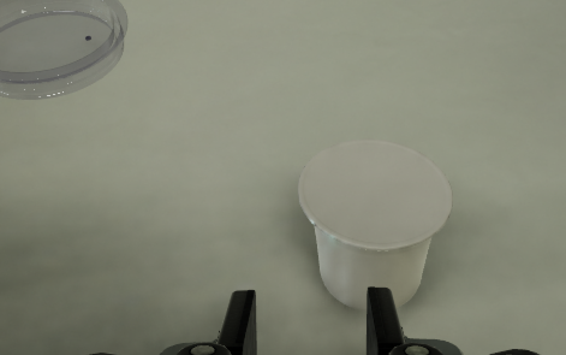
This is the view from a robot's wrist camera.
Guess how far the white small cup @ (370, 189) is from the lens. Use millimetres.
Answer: 249mm
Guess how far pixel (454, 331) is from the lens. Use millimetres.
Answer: 264mm
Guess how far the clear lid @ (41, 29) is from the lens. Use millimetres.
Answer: 389mm
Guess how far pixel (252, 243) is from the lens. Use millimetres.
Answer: 295mm
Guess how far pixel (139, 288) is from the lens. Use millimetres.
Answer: 282mm
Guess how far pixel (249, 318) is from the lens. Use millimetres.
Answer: 185mm
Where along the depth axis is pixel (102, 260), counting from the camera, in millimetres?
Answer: 292mm
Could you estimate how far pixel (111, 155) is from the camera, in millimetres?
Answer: 332mm
